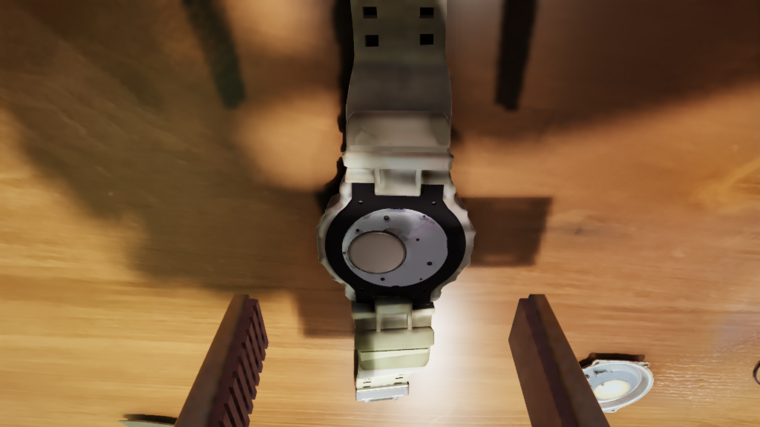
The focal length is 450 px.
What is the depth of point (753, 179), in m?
0.152
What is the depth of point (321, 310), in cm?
19.3
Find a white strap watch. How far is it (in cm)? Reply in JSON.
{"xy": [385, 193], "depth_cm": 13.2}
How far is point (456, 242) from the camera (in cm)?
14.8
